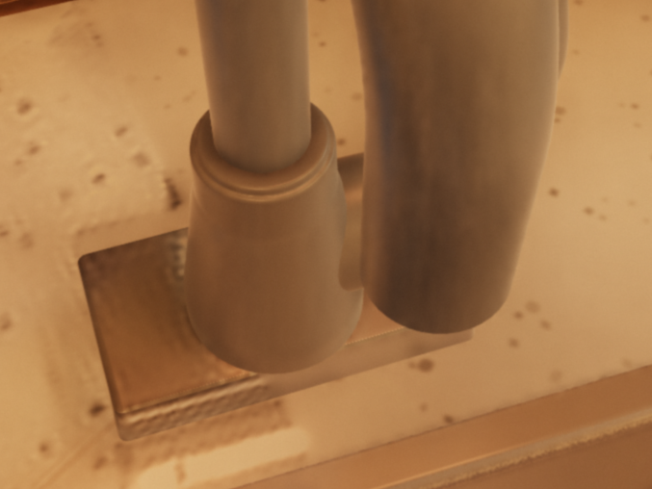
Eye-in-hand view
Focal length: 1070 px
Distance from camera: which is greater, the spot at (574, 338) or the tap spout @ (471, 202)? Tell me briefly.

The spot at (574, 338) is the farther one.

Between the spot at (387, 11) and the spot at (91, 239), which is further from where the shot was taken? Tell me briefly.

Probably the spot at (91, 239).

How much distance separates the camera from the spot at (588, 231)? Tell me briefly.

Around 290 mm.

What distance is there between the tap spout @ (471, 202) and the spot at (588, 231)? Tell me briefly.

About 192 mm, straight-line.

Is the spot at (232, 480) at less than 610 mm from the camera? Answer yes or no.

yes

